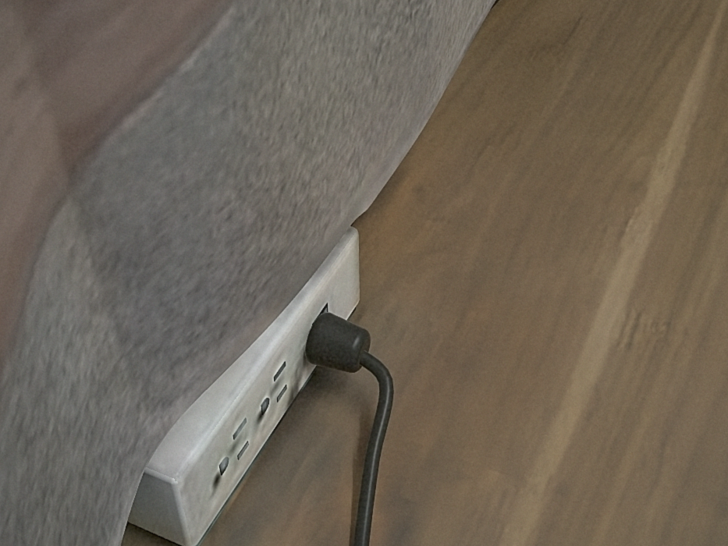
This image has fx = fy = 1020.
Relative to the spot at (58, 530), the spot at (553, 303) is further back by 19.5 cm.
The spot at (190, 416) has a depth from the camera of 35.3 cm.
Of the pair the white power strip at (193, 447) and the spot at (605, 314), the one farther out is the spot at (605, 314).
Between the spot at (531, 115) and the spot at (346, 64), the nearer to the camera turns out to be the spot at (346, 64).
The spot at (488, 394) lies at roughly 42.5 cm from the camera.
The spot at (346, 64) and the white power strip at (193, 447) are 14.6 cm apart.
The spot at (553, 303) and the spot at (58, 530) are 26.2 cm apart.
